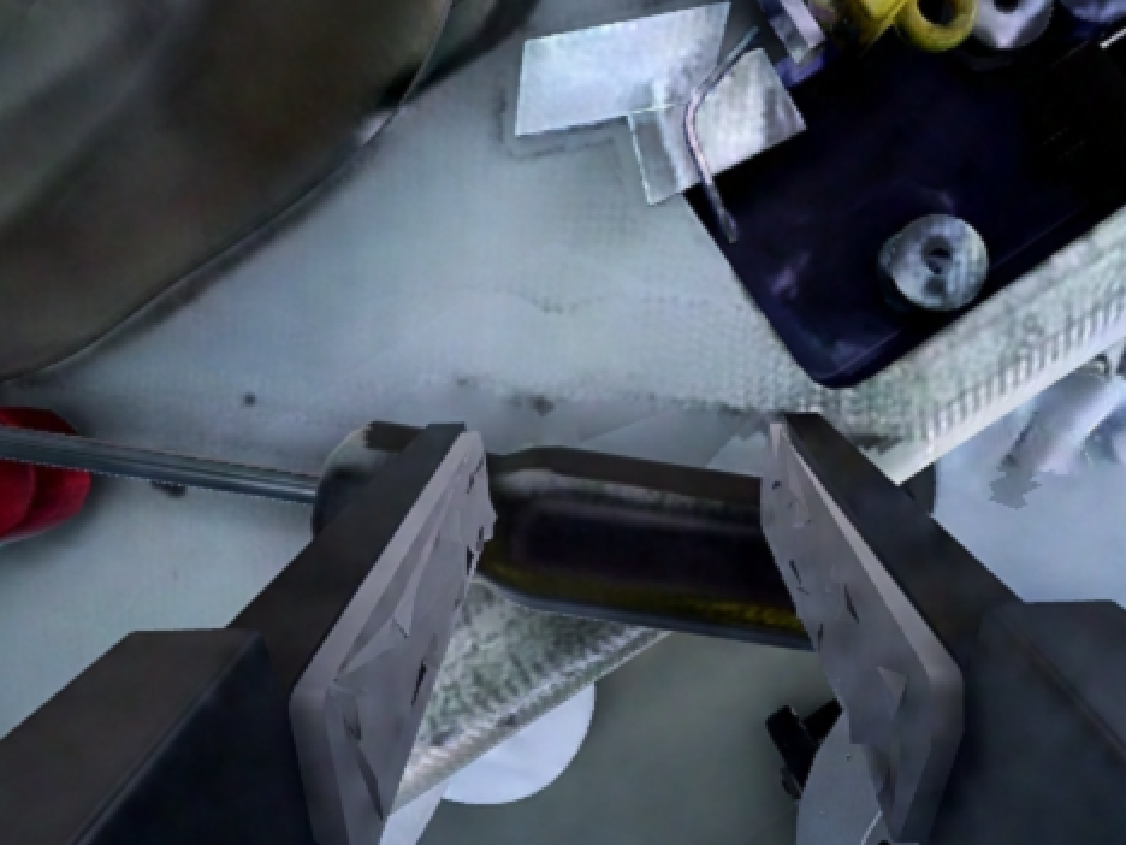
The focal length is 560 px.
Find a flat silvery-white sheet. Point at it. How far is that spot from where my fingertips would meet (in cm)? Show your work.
Where the fingertips would meet: at (625, 481), depth ~ 7.1 cm
Flat silvery-white sheet: at (670, 54), depth ~ 12.1 cm
Ahead = object depth - fingertip depth = 12.1 - 7.1 = 5.0 cm
Right of the fingertips ~ 0.9 cm
Down from the fingertips ~ -8.4 cm
Total distance = sqrt(ahead**2 + right**2 + down**2) = sqrt(5.0**2 + 0.9**2 + (-8.4)**2) = 9.8 cm
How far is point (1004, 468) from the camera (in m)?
0.863
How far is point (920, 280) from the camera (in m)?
0.126
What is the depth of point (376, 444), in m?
0.095
